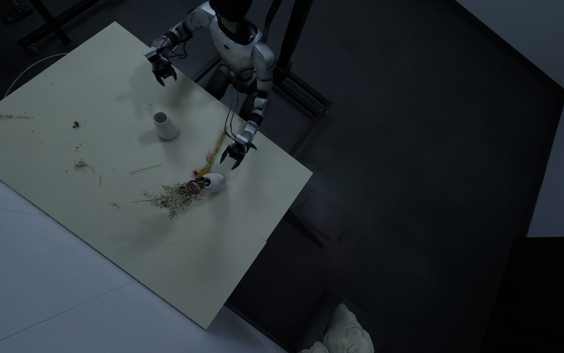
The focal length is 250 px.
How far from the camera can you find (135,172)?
1040 millimetres

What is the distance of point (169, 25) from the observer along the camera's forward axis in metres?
2.07

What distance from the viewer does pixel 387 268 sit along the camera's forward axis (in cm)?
197.7

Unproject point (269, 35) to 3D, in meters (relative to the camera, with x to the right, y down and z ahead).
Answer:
(-0.119, -1.295, 2.277)

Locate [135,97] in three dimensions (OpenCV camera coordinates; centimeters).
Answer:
(-66.0, -35.4, 111.8)

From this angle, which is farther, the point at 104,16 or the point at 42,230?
the point at 104,16

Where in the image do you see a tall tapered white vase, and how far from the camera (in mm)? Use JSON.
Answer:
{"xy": [165, 122], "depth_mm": 983}

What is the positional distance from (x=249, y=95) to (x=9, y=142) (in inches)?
39.51

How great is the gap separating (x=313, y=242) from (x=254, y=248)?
912mm

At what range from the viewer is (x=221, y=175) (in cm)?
112.0

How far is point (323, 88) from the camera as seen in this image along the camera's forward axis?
7.440ft

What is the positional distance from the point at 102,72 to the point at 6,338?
109.1 centimetres

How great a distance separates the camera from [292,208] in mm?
1922

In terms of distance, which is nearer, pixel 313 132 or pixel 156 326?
pixel 156 326

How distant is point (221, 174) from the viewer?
112.1 centimetres

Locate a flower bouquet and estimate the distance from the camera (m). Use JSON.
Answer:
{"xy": [193, 193], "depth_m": 0.850}

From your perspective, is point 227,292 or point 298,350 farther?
point 298,350

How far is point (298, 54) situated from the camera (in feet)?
7.55

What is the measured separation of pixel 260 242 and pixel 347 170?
1.26 metres
